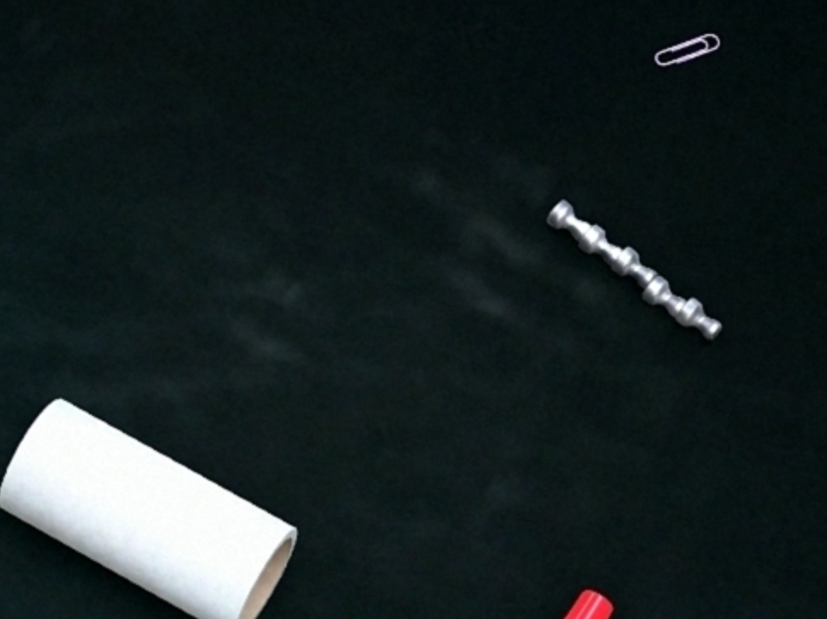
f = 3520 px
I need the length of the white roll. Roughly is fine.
0.1 m
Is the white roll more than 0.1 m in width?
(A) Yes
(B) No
B
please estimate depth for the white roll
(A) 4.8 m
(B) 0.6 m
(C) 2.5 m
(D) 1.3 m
D
